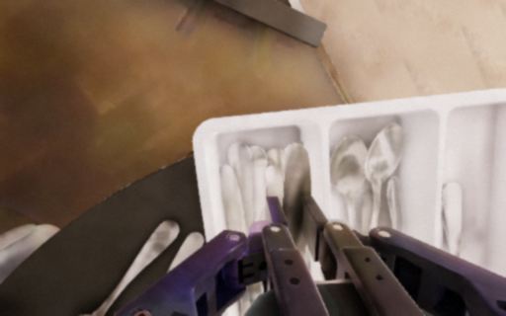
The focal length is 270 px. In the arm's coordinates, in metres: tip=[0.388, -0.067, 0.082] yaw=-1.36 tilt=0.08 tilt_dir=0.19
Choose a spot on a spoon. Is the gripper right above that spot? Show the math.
Spoon: pixel (352, 168)
Where the gripper would land: (272, 179)
Error right in the picture ~ 0.075 m
Error up in the picture ~ 0.007 m
Picture right, in the arm's axes = (cos(yaw), sin(yaw)) = (cos(-1.36), sin(-1.36)) = (0.209, -0.978)
Picture up, in the arm's axes = (-sin(yaw), cos(yaw)) = (0.978, 0.209)
Move = error right * picture right + error up * picture up = 0.075 * (0.209, -0.978) + 0.007 * (0.978, 0.209) = (0.023, -0.072) m
Goal = tip + move = (0.388, -0.067) + (0.023, -0.072) = (0.411, -0.139) m
Distance to move = sqrt(0.023**2 + (-0.072)**2) = 0.076 m
Lined up (within 0.02 m)? 0.076 >= 0.02, so no
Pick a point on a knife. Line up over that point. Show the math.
Knife: pixel (234, 212)
Where the gripper would land: (272, 179)
Error right in the picture ~ -0.034 m
Error up in the picture ~ -0.032 m
Picture right, in the arm's axes = (cos(yaw), sin(yaw)) = (cos(-1.36), sin(-1.36)) = (0.209, -0.978)
Picture up, in the arm's axes = (-sin(yaw), cos(yaw)) = (0.978, 0.209)
Move = error right * picture right + error up * picture up = -0.034 * (0.209, -0.978) + (-0.032) * (0.978, 0.209) = (-0.038, 0.027) m
Goal = tip + move = (0.388, -0.067) + (-0.038, 0.027) = (0.350, -0.040) m
Distance to move = sqrt((-0.038)**2 + 0.027**2) = 0.047 m
Already lined up (within 0.02 m)? 0.047 >= 0.02, so no
